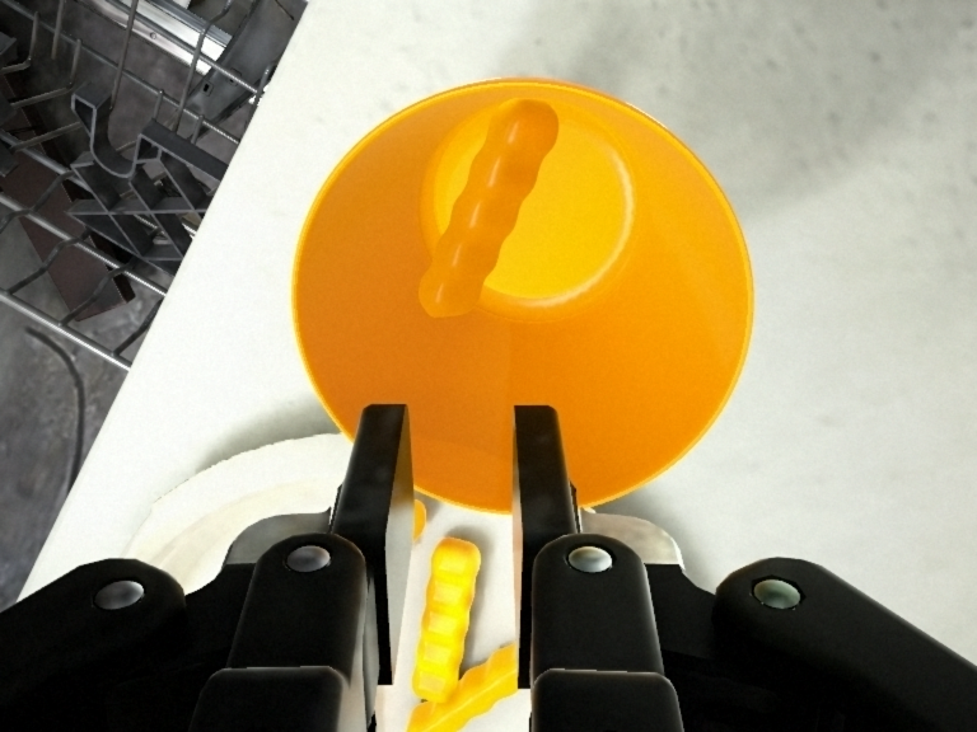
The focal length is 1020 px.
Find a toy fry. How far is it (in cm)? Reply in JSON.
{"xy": [512, 148], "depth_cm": 19.3}
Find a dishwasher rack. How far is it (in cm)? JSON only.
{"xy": [258, 62], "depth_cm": 55.4}
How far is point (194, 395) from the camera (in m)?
0.27
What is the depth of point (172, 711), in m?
0.10
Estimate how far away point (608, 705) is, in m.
0.08
